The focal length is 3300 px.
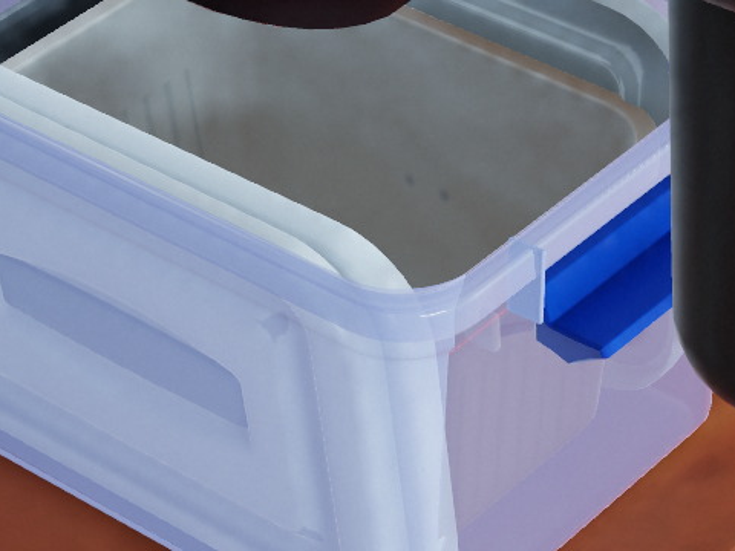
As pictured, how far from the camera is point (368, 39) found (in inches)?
51.40

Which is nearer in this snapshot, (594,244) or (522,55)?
(594,244)

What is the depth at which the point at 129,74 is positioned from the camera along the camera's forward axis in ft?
4.331

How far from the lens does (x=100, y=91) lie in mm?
1310

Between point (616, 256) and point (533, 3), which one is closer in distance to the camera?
point (616, 256)

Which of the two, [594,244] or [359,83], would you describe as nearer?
[594,244]

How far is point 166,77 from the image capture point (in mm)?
1337

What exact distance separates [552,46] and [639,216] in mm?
151

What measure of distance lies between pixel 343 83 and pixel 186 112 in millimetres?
71

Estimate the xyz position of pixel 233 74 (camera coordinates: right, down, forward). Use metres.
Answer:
(-0.055, -0.083, 1.355)

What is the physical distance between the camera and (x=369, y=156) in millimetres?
1331

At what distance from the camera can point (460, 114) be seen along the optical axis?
128.8 cm

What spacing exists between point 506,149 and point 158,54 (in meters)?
0.152

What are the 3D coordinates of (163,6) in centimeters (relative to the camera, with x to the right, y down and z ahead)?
(-8.2, -10.8, 132.4)

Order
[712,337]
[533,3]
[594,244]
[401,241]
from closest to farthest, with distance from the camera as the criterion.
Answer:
[712,337], [594,244], [533,3], [401,241]

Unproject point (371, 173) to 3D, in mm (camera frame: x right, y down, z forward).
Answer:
(2, -41, 1334)

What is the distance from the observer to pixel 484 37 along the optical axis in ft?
4.191

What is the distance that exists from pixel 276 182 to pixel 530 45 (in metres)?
0.158

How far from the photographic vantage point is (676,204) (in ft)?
2.721

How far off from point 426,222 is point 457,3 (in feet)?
0.323

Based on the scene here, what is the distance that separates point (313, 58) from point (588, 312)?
26.4 cm

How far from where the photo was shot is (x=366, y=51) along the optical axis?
130.9 centimetres

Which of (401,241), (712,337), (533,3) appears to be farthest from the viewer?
(401,241)
